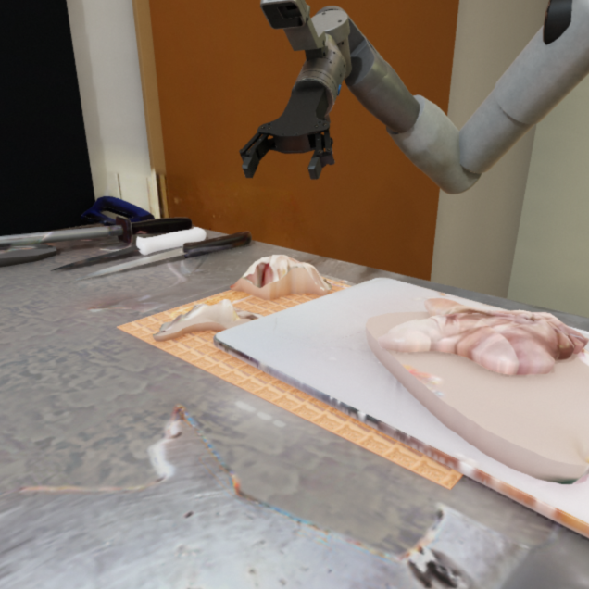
<question>How far back from the lens is the black handled honing steel at pixel (179, 224)?</question>
<answer>959 mm</answer>
<question>How far back from the lens is the flat orange mat at pixel (184, 349)?</question>
<answer>481 mm</answer>
<question>How far back from the lens is the pale meat slab at pixel (567, 439)?</question>
<answer>299 mm</answer>
